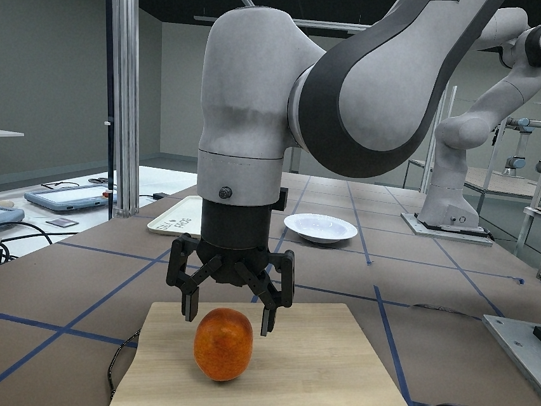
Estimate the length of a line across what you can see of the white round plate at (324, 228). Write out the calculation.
True span ≈ 21.0 cm
Opposite edges: (284, 223), (356, 234)
Span in pixels = √((356 - 284)² + (234 - 223)²) = 73 px
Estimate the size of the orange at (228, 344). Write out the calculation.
True span ≈ 6.9 cm
Opposite edges: (194, 340), (252, 348)
Span in pixels = √((252 - 194)² + (348 - 340)²) = 59 px
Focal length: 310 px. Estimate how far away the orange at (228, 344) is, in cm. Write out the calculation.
Depth = focal length × true span / span in pixels = 310 × 6.9 / 59 = 36.3 cm
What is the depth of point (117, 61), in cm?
79.7
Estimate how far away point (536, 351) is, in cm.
49.8
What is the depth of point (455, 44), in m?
0.22
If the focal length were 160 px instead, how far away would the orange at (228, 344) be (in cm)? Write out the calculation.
Depth = focal length × true span / span in pixels = 160 × 6.9 / 59 = 18.7 cm
